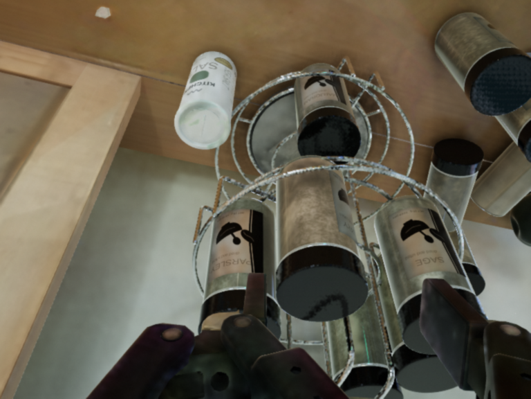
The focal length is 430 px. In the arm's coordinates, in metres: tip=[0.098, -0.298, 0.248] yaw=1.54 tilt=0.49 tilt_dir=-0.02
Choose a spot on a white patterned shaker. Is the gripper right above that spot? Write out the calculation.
White patterned shaker: at (215, 84)
Where the gripper would land: (301, 43)
Offset right in the image ≈ -0.067 m
Offset up in the image ≈ -0.010 m
Image right, in the arm's axes = (cos(yaw), sin(yaw)) = (cos(1.54), sin(1.54)) = (0.031, 1.000)
Image up, in the arm's axes = (-sin(yaw), cos(yaw)) = (-1.000, 0.031)
Move = offset right * image right + offset up * image up = -0.067 * (0.031, 1.000) + (-0.010) * (-1.000, 0.031) = (0.008, -0.067) m
Target = tip + move = (0.098, -0.298) + (0.008, -0.067) = (0.106, -0.365) m
Length of the move = sqrt(0.008^2 + (-0.067)^2) = 0.067 m
Lined up (within 0.02 m)? 0.067 >= 0.02, so no
